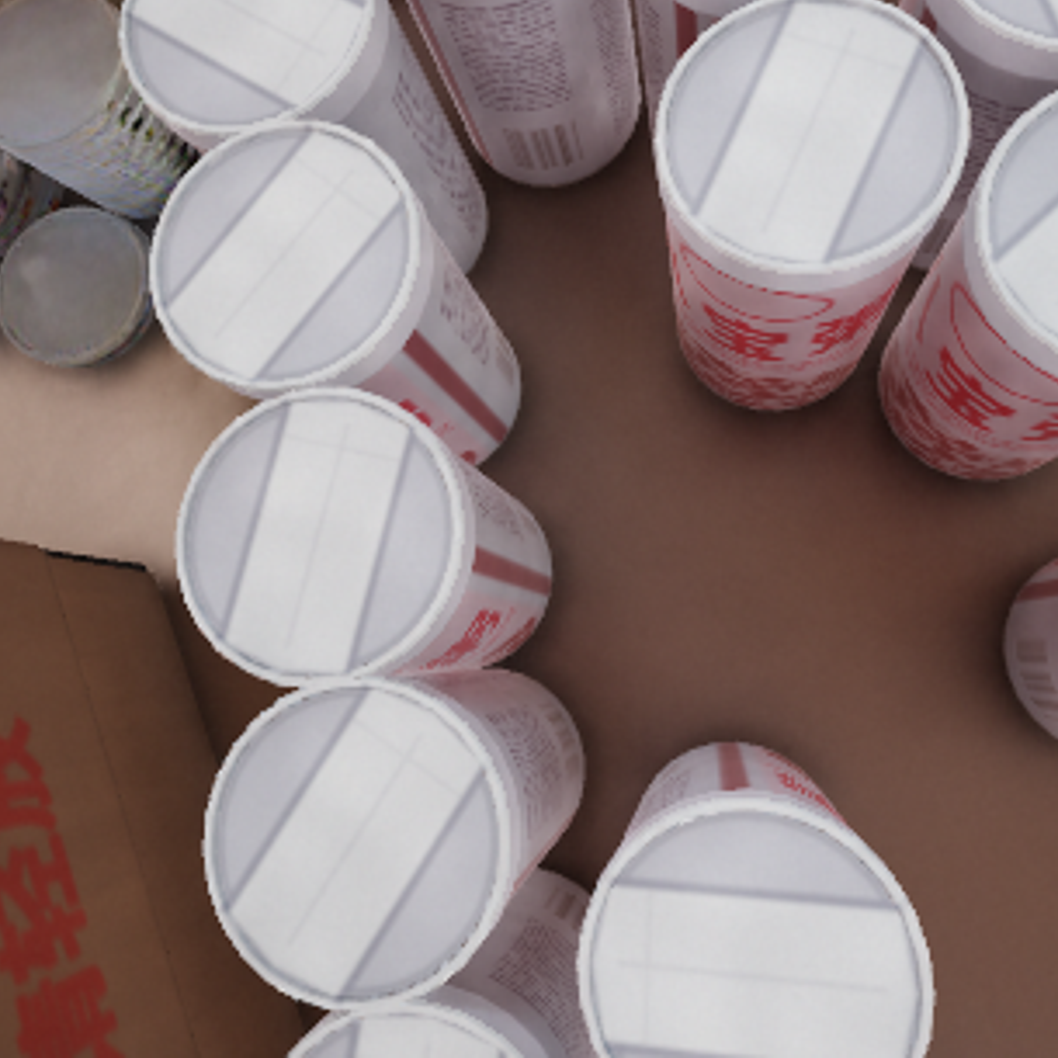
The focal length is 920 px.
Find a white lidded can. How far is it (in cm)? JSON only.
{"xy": [407, 816], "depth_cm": 18.8}
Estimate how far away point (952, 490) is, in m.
0.298
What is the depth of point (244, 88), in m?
0.221
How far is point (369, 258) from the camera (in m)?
0.209
